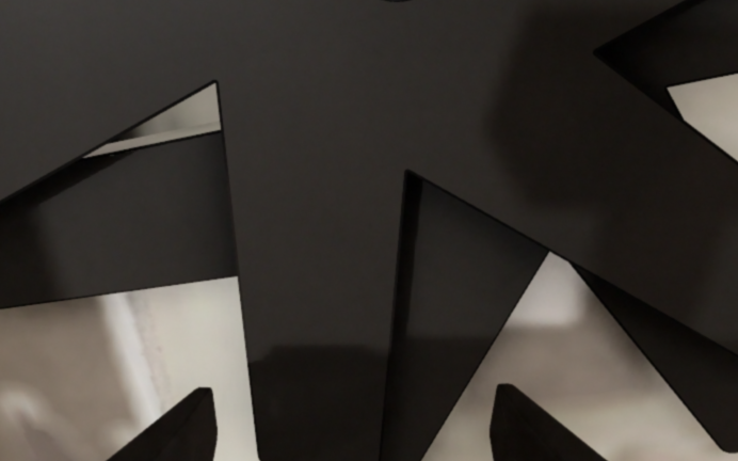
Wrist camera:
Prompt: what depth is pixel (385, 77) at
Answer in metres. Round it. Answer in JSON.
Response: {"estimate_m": 0.09}

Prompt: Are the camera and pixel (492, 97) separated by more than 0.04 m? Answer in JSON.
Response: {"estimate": true}

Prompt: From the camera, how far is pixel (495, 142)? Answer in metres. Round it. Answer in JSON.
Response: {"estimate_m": 0.09}

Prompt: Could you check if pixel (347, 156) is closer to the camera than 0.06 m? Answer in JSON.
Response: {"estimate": false}

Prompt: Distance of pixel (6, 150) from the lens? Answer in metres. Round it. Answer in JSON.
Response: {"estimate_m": 0.09}

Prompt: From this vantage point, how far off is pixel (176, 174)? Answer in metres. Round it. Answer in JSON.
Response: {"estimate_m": 0.11}

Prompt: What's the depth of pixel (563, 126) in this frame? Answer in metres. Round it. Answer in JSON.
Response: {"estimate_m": 0.09}

